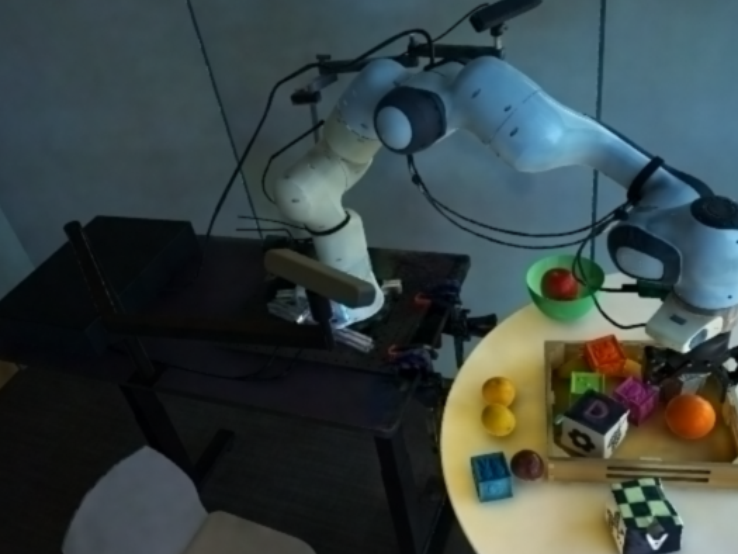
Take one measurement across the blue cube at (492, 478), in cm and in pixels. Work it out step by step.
Real span: about 7.6 cm
Endpoints: (487, 454), (497, 500)
Apparent span = sqrt((497 - 487)^2 + (500 - 454)^2) = 47 px
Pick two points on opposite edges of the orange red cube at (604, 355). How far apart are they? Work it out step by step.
Real span: about 7.6 cm
Endpoints: (599, 337), (610, 376)
Apparent span = sqrt((610 - 599)^2 + (376 - 337)^2) = 41 px
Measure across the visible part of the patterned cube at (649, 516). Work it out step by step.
Real span: about 10.4 cm
Endpoints: (608, 525), (675, 511)
Apparent span = sqrt((675 - 608)^2 + (525 - 511)^2) = 68 px
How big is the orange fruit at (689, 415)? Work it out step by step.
Real span: about 6.9 cm
Endpoints: (674, 431), (705, 400)
Apparent span = sqrt((705 - 674)^2 + (431 - 400)^2) = 44 px
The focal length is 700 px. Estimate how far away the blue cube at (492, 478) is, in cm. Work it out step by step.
Distance = focal length * real span / apparent span = 700 * 7.6 / 47 = 113.2 cm
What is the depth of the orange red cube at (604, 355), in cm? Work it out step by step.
Distance = focal length * real span / apparent span = 700 * 7.6 / 41 = 129.8 cm
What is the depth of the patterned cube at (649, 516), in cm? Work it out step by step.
Distance = focal length * real span / apparent span = 700 * 10.4 / 68 = 107.1 cm
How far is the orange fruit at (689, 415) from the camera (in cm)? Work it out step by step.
Distance = focal length * real span / apparent span = 700 * 6.9 / 44 = 109.8 cm
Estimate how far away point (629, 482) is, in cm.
102.9
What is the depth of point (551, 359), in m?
1.302
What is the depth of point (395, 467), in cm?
185.9
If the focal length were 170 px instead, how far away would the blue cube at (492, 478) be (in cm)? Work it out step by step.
Distance = focal length * real span / apparent span = 170 * 7.6 / 47 = 27.5 cm
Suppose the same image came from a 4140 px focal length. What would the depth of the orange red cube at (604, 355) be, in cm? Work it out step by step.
Distance = focal length * real span / apparent span = 4140 * 7.6 / 41 = 767.4 cm
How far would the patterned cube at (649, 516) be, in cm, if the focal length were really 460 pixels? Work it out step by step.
Distance = focal length * real span / apparent span = 460 * 10.4 / 68 = 70.4 cm
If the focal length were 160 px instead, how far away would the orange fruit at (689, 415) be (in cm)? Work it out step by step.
Distance = focal length * real span / apparent span = 160 * 6.9 / 44 = 25.1 cm
